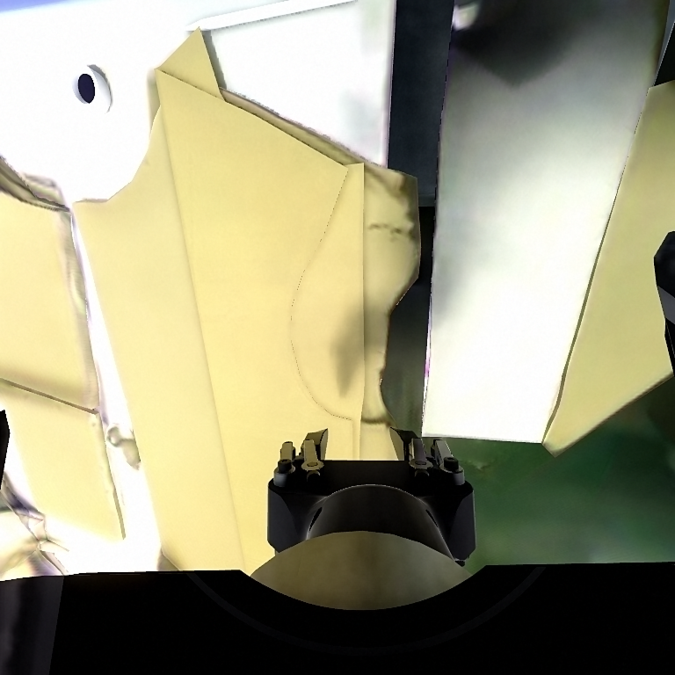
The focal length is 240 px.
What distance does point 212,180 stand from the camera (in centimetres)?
21.3

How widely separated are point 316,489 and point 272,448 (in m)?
0.22

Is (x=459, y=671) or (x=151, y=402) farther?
(x=151, y=402)

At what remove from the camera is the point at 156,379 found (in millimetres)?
308

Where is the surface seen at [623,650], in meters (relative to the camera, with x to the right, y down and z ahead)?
(0.012, 0.013, 0.010)

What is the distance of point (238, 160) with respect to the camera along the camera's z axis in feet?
0.67

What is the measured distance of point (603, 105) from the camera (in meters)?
0.21

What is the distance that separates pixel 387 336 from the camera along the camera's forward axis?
9.14 inches

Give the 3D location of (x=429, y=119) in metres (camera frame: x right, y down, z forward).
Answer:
(0.213, -0.506, 0.562)

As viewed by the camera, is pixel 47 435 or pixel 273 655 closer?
pixel 273 655

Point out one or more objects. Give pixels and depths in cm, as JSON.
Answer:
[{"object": "short white cylinder", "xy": [98, 97], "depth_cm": 21.4}, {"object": "white flat panel", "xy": [533, 262], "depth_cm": 26.9}, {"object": "large tan sheet", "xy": [310, 365], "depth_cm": 25.3}]

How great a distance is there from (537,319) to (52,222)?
0.56 metres

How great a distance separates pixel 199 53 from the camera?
7.39 inches

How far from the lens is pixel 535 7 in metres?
0.20

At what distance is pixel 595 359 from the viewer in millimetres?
310

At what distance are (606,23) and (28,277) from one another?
0.62 m

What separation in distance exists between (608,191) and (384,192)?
9.30 inches

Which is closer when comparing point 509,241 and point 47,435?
point 509,241
